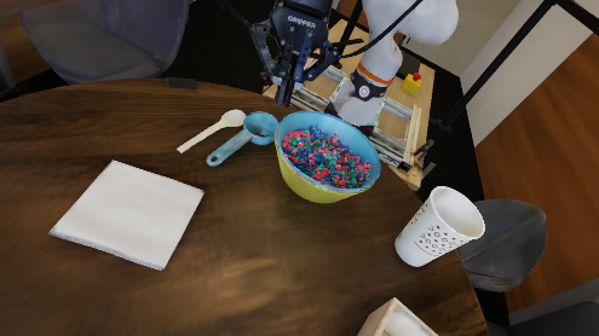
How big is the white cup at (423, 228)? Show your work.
Physical size ≈ 13.0 cm
Edges: (394, 243), (474, 204)
Size in the image = sqrt((474 - 394)^2 + (243 - 204)^2) = 89 px
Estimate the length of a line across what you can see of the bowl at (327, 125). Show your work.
Physical size ≈ 17.4 cm
Edges: (281, 120), (373, 182)
Size in the image = sqrt((373 - 281)^2 + (182 - 120)^2) = 111 px
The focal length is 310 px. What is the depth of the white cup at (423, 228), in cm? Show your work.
Distance from the camera = focal length * physical size / size in the image = 310 * 13.0 / 89 = 45.3 cm
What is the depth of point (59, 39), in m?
1.388
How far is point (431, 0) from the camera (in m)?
0.748
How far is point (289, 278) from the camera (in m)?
0.405
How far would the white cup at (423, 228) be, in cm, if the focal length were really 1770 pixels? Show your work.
Distance from the camera = focal length * physical size / size in the image = 1770 * 13.0 / 89 = 258.5 cm
